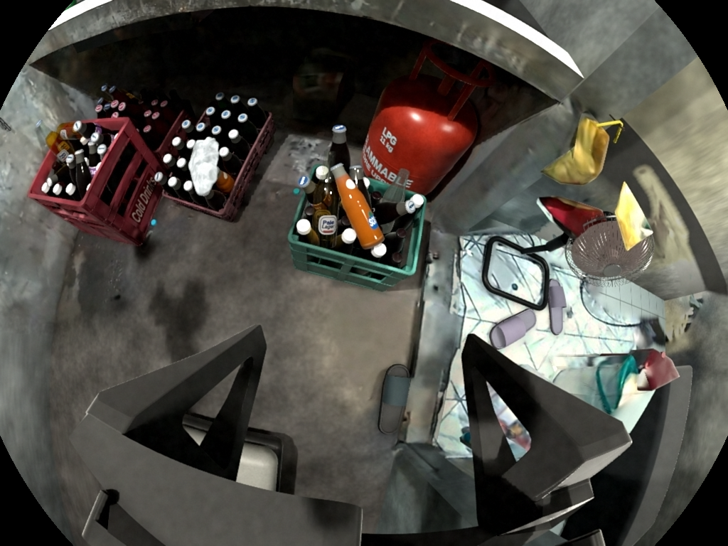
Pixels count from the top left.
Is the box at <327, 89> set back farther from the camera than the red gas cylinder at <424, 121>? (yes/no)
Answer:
Yes.
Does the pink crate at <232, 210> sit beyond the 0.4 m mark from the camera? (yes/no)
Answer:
Yes.
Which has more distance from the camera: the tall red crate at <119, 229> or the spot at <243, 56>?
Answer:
The spot at <243, 56>.
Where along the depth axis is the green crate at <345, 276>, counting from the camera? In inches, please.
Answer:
31.8 in.
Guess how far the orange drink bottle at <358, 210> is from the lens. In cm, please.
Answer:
57.4 cm.
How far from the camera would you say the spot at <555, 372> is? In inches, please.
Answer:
36.5 in.
